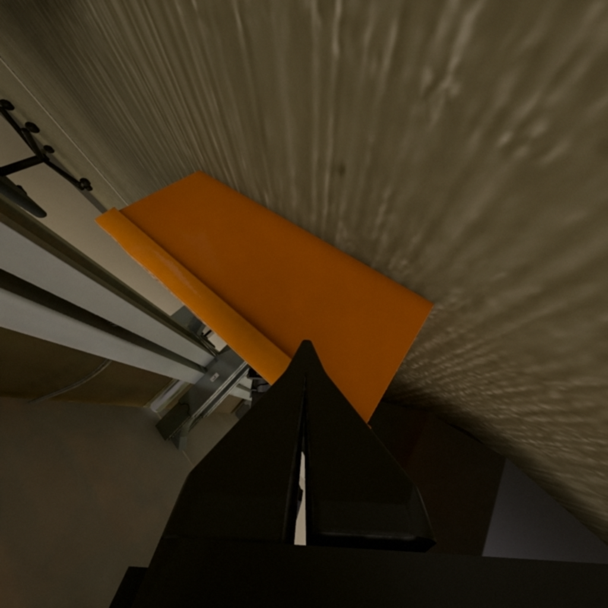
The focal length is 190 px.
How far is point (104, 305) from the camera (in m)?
0.597
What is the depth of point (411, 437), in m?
0.298
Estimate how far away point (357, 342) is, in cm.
17.7
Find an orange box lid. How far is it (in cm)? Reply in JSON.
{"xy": [148, 250], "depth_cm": 22.7}
